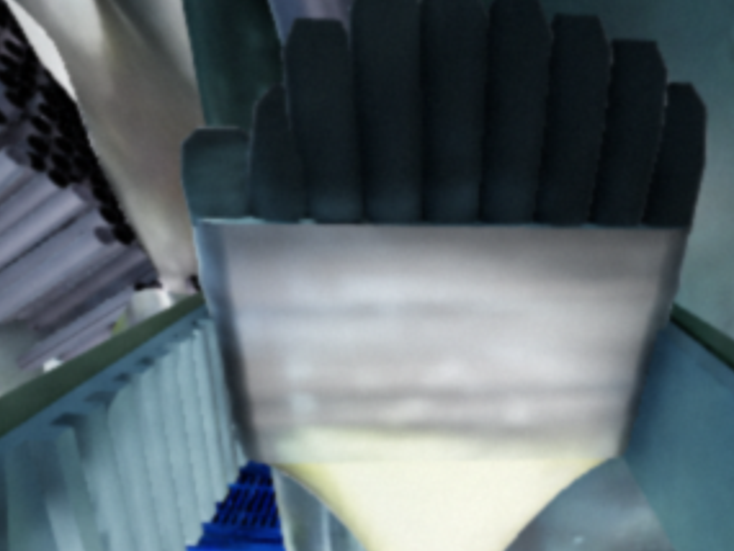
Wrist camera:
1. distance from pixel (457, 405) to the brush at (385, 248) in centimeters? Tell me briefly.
Looks like 2.4 centimetres.
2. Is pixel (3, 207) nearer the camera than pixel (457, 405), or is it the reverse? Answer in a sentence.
It looks like pixel (457, 405) is nearer.
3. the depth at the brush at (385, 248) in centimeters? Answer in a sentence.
The brush at (385, 248) sits about 6.1 centimetres away.
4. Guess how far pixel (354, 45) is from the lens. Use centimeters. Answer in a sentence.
I'd say 5.9 centimetres.
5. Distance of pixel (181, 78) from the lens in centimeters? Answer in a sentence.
It's roughly 60.0 centimetres from the lens.
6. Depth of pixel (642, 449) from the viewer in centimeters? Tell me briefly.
About 6.5 centimetres from the camera.
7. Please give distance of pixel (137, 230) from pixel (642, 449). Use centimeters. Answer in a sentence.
The distance is about 37.2 centimetres.
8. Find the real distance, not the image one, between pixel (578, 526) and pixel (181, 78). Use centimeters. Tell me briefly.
approx 57.7 centimetres
